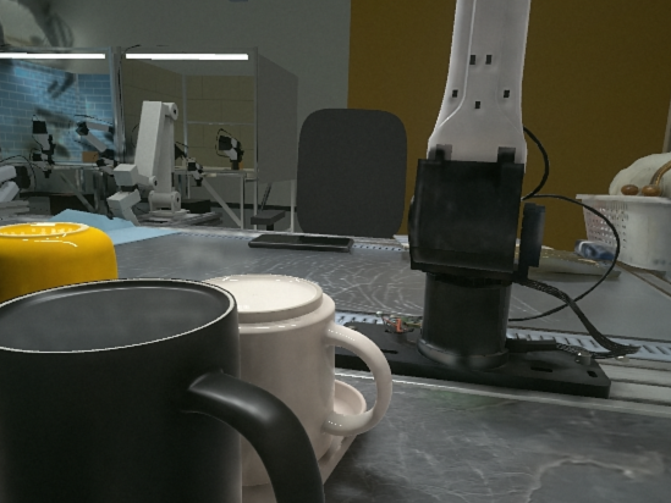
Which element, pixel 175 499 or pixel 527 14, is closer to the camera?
pixel 175 499

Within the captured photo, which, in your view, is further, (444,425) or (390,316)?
(390,316)

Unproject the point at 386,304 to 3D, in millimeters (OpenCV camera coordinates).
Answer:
(55, 56, 491)

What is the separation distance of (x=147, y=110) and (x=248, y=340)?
3.087 feet

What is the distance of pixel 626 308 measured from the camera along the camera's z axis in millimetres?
498

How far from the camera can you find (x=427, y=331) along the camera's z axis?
13.71 inches

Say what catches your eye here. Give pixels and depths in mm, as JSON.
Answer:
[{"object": "black phone", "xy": [317, 242], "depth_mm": 767}]

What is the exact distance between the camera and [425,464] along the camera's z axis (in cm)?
24.1

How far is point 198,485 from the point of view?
5.87 inches

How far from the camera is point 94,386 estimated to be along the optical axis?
127 millimetres

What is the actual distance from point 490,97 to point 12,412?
0.29 meters

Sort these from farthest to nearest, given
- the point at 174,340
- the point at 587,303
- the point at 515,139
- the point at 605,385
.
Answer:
the point at 587,303, the point at 605,385, the point at 515,139, the point at 174,340

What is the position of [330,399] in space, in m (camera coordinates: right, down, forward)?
(-0.002, 0.077, 0.242)

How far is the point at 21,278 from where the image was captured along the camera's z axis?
27.3cm

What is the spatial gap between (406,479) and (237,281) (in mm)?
138

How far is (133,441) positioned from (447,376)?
24.4 centimetres

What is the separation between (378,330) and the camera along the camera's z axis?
396mm

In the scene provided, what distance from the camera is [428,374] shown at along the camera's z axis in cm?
33.5
